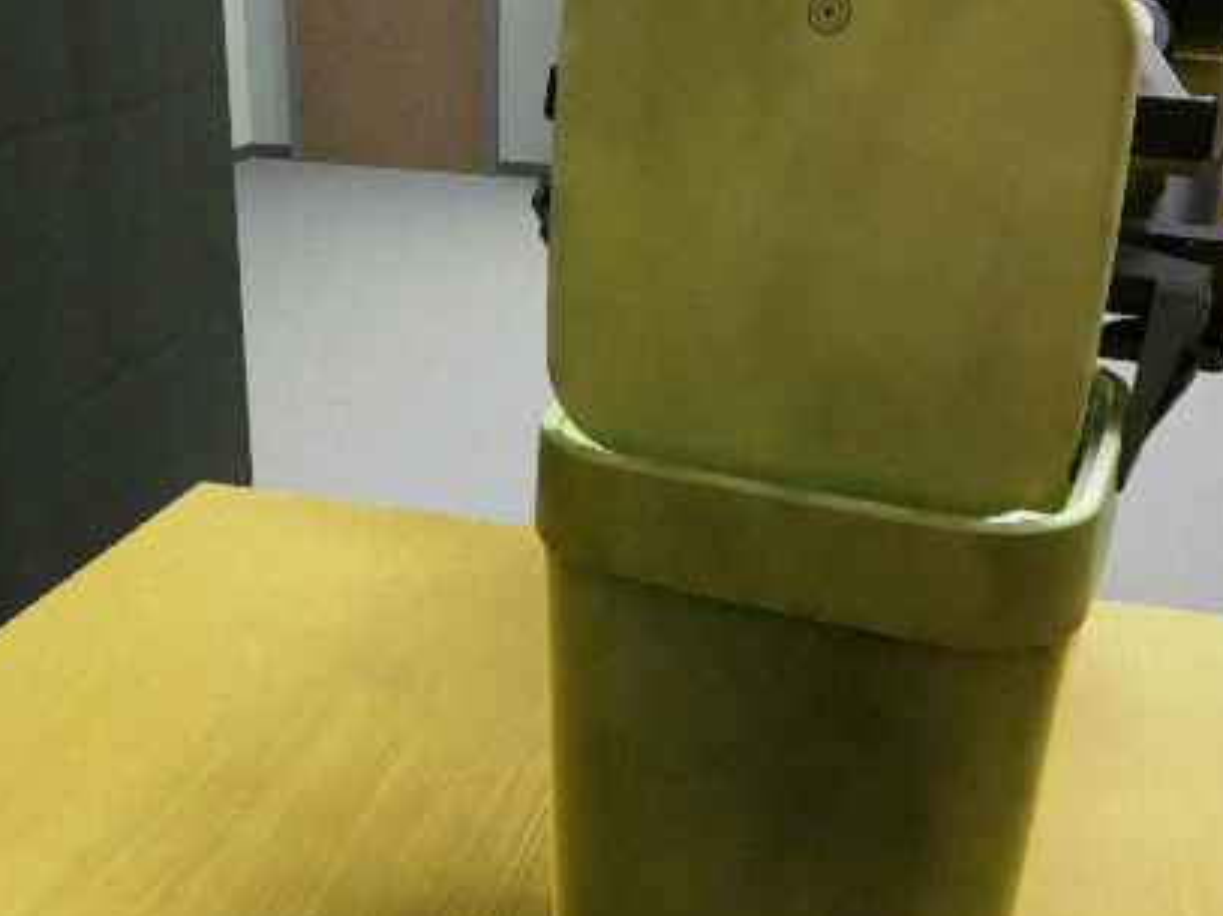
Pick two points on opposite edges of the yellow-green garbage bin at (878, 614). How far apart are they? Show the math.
True span ≈ 20.7 cm
Edges: (535, 519), (1108, 547)
Apparent span = √((1108 − 535)² + (547 − 519)²) = 574 px
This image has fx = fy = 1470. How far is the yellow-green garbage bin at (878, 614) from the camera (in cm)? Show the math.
Depth = focal length × true span / apparent span = 1470 × 20.7 / 574 = 53.0 cm
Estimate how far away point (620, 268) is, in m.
0.527
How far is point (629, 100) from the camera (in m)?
0.509
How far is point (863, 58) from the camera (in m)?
0.474
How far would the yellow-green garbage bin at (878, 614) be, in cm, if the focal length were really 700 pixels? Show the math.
Depth = focal length × true span / apparent span = 700 × 20.7 / 574 = 25.2 cm
